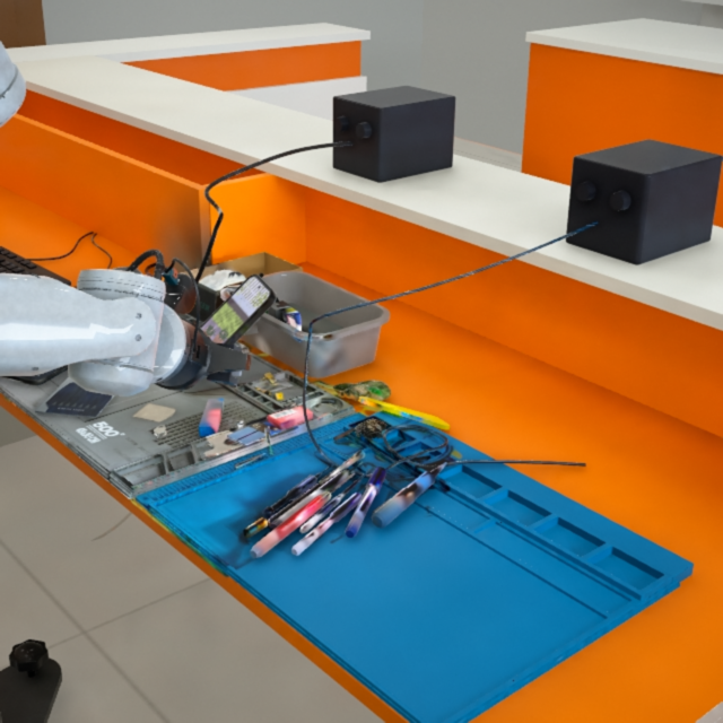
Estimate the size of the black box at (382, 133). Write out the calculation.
Real size ≈ 17.9 cm
Opposite edges: (333, 133), (453, 135)
Apparent size = √((453 − 333)² + (135 − 133)²) = 120 px
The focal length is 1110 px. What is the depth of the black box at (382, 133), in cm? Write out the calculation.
Depth = focal length × real size / apparent size = 1110 × 17.9 / 120 = 165.6 cm
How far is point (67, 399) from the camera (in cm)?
131.5
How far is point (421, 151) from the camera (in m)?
1.619
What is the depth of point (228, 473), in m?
1.161
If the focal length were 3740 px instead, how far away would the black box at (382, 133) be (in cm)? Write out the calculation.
Depth = focal length × real size / apparent size = 3740 × 17.9 / 120 = 557.9 cm
